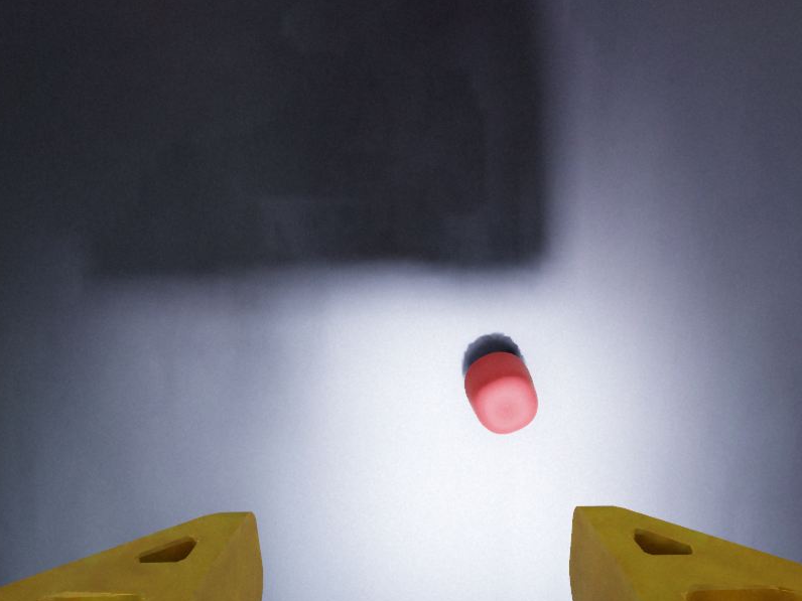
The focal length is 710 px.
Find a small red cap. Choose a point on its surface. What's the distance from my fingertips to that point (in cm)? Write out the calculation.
Where the fingertips would meet: pixel (410, 540), depth: about 9.1 cm
Small red cap: pixel (490, 393), depth: about 15.3 cm
Ahead = object depth - fingertip depth = 15.3 - 9.1 = 6.2 cm
Right of the fingertips: about 1.8 cm
Down from the fingertips: about -0.6 cm
Total distance = sqrt(ahead^2 + right^2 + down^2) = sqrt(6.2^2 + 1.8^2 + (-0.6)^2) = 6.5 cm
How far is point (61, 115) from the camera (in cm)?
15.7
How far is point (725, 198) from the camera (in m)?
0.161
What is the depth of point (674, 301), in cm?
16.5
